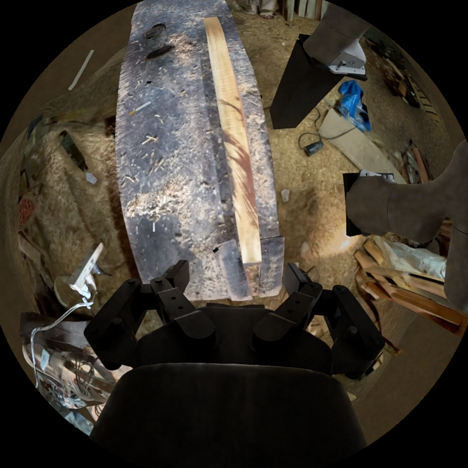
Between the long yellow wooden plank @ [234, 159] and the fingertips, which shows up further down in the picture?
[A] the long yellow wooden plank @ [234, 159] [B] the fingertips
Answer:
B
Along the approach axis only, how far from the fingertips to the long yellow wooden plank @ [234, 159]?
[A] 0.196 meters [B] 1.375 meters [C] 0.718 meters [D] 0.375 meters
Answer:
A
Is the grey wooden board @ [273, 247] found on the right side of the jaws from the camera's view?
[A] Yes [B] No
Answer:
A
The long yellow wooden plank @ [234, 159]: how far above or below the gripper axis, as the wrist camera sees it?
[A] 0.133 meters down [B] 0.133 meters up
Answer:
B
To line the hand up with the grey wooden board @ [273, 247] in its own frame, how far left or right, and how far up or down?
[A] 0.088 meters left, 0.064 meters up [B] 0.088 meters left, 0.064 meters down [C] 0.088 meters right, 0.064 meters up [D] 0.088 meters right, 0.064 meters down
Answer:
D
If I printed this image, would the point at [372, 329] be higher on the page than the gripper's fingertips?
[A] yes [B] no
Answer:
B
